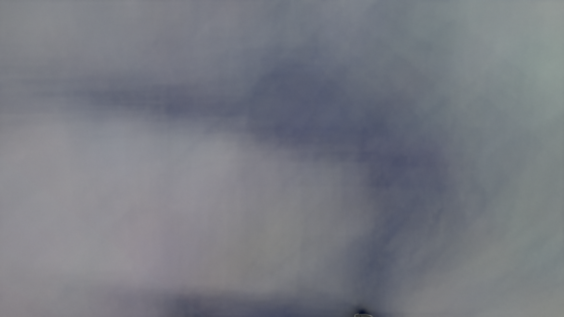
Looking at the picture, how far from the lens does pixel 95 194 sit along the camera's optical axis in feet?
0.265

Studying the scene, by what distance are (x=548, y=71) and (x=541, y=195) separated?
0.026m

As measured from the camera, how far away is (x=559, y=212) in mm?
88

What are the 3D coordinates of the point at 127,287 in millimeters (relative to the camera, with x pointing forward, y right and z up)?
(89, -32, -27)

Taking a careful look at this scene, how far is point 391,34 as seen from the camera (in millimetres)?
73

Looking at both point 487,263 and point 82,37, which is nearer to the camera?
point 82,37

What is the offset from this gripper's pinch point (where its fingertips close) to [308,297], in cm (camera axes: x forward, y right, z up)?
(-0.1, 1.0, 1.1)

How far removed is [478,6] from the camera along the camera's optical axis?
0.072 meters

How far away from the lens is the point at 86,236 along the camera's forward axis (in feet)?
0.275

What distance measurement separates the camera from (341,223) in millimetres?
86

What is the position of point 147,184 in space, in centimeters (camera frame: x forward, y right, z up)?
(8.1, -2.6, -0.5)

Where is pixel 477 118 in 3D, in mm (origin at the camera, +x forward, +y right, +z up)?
(80, 37, 7)

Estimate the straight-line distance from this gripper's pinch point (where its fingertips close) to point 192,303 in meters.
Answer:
0.018

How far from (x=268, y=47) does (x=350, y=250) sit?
0.045 metres

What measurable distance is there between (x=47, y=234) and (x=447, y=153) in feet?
0.262

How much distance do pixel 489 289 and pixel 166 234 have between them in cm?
7.2

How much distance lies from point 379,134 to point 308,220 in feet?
0.073

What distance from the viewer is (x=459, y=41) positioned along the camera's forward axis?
7.4 cm

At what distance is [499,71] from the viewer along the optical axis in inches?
3.02

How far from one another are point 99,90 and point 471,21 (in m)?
0.065

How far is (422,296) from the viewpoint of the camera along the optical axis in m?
0.094

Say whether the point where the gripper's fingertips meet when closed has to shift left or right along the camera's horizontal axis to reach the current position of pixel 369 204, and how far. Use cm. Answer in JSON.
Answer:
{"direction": "right", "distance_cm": 2.1}
